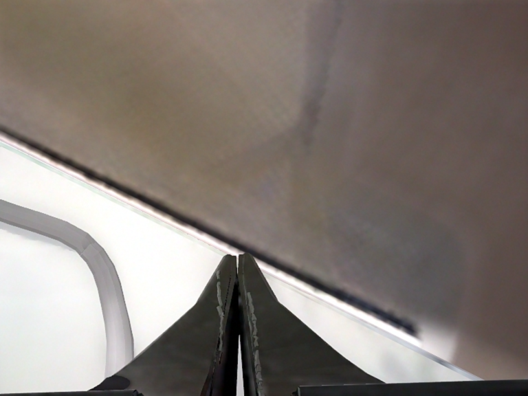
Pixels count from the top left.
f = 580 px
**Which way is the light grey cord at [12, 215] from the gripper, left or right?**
left

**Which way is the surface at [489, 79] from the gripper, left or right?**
right

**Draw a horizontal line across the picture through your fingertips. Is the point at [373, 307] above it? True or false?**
false

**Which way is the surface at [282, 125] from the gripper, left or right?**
right

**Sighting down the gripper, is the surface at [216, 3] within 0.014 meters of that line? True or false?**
false

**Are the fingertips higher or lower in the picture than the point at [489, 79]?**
lower

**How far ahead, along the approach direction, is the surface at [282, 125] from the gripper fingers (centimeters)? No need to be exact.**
4 centimeters

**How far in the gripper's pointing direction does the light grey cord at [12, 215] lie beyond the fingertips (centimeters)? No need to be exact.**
1 centimeter

